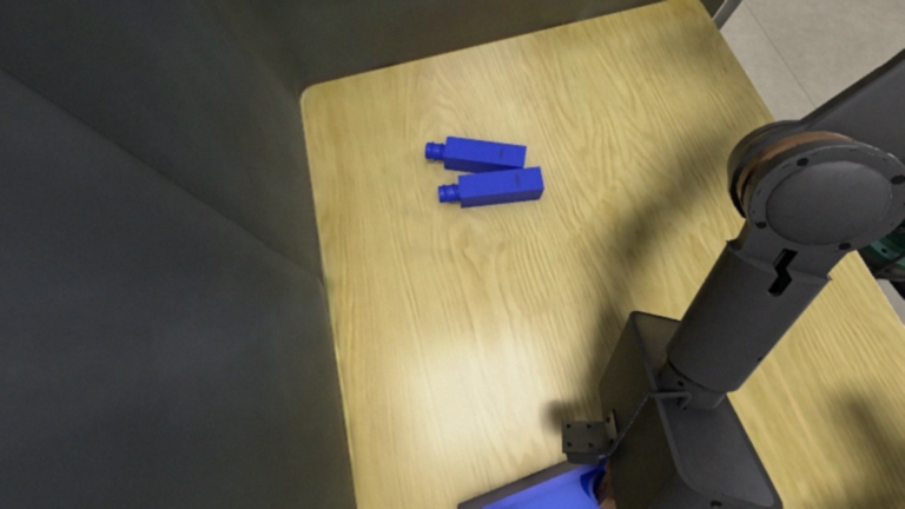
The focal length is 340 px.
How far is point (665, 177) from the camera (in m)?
0.427
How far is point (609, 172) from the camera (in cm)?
43.3
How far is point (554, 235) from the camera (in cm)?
41.3
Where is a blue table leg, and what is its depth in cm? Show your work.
Location: (530, 189)
Endpoints: (438, 194), (542, 182)
Apparent span = √((542 − 438)² + (194 − 182)²) = 105 px
Actual span ≈ 12.3 cm
Distance from the camera = focal length × actual span ÷ apparent span = 340 × 12.3 ÷ 105 = 39.8 cm
